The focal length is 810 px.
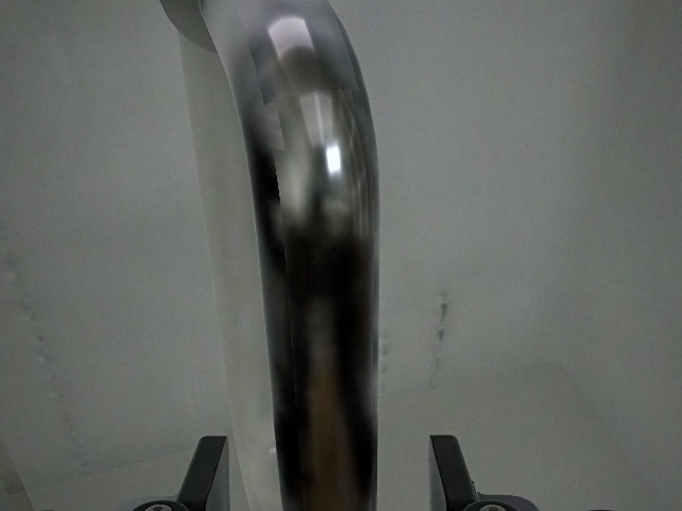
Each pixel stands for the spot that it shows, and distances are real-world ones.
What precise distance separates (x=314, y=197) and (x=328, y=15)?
0.030 metres

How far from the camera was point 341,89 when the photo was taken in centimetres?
12.1

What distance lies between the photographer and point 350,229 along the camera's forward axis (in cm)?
12.6

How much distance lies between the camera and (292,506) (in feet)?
0.550

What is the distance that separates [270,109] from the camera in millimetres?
120

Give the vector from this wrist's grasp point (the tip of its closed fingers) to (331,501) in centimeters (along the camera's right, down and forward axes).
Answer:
(0.1, -0.3, -3.7)

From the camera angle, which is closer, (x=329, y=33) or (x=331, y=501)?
(x=329, y=33)

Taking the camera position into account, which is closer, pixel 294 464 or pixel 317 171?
pixel 317 171

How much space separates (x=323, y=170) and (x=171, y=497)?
8.5 centimetres

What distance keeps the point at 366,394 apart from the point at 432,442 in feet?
0.147

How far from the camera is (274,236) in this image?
12.7cm

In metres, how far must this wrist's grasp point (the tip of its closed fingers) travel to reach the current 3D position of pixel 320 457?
0.047

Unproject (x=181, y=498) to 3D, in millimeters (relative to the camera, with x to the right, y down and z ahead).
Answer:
(-32, 48, 160)

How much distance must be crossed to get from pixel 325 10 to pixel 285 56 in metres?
0.013

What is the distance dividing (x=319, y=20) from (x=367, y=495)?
96 millimetres

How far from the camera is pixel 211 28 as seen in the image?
0.139 meters

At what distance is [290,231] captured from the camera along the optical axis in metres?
0.125

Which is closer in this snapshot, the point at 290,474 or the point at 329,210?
the point at 329,210

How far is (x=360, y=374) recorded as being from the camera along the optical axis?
14.5cm

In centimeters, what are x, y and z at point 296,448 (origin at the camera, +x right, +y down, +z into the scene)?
(-0.8, 3.7, 15.5)

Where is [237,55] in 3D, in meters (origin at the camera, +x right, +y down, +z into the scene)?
(-0.016, -0.031, 0.126)

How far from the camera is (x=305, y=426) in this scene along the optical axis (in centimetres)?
15.0

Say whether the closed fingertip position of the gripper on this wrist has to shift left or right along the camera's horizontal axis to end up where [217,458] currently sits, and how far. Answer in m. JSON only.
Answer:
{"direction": "left", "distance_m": 0.024}
